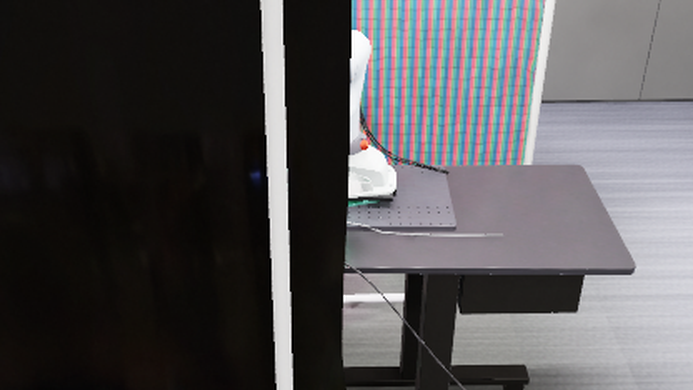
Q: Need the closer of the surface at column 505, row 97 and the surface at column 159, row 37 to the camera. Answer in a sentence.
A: The surface at column 159, row 37 is closer to the camera.
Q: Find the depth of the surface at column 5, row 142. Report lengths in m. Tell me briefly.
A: Approximately 1.42 m.
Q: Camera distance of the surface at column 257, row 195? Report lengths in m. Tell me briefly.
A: 1.53 m, roughly.
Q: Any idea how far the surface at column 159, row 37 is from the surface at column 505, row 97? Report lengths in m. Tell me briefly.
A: Looks like 1.94 m.
